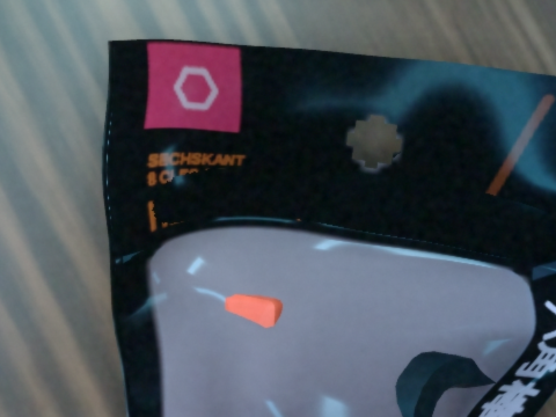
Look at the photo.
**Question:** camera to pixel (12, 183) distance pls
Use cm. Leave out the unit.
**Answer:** 11.7

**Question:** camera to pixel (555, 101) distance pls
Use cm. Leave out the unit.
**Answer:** 9.2

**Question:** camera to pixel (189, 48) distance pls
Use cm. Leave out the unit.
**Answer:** 9.5

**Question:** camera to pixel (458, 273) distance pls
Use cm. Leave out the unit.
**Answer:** 10.5

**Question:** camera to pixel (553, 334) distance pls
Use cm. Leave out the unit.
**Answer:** 10.0

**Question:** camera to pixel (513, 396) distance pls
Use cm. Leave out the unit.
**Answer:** 10.2

